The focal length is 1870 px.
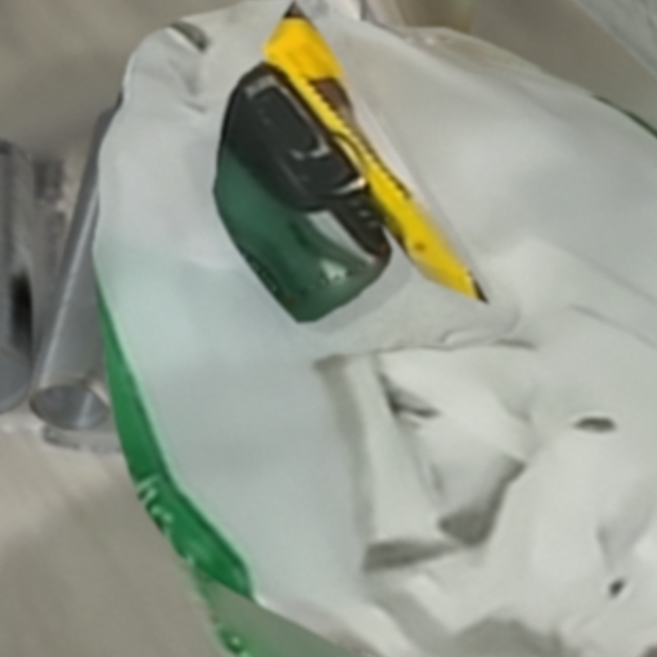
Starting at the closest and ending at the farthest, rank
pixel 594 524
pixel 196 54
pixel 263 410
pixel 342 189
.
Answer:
pixel 594 524
pixel 263 410
pixel 342 189
pixel 196 54

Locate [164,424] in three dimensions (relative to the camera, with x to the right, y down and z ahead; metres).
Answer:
(-0.048, 0.028, 0.544)

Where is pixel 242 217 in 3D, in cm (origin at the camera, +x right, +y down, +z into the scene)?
(-2.7, -3.5, 58.7)

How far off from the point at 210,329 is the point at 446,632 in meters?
0.126

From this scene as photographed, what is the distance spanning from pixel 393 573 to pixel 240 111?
0.595 feet

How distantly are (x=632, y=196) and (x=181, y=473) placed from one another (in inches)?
6.94

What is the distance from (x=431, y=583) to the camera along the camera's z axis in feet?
1.653

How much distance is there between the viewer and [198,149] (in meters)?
0.617

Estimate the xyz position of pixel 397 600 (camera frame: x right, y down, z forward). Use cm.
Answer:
(1.8, 7.3, 50.1)

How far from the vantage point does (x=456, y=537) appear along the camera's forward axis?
1.678ft

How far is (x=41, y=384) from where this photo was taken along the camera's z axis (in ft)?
1.912

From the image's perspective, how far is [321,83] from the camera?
625 mm

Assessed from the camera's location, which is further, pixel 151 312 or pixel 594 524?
pixel 151 312

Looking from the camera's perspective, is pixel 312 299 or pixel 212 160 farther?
pixel 212 160

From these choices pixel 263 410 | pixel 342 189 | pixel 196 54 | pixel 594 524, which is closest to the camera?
pixel 594 524

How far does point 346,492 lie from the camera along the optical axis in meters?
0.521

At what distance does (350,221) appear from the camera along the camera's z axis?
583 millimetres

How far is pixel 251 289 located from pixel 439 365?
0.071 m

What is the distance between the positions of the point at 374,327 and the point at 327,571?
92 millimetres

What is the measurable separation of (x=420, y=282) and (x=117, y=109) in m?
0.124

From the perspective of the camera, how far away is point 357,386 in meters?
0.543

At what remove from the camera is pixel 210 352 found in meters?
0.558

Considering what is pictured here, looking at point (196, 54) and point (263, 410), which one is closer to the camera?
point (263, 410)
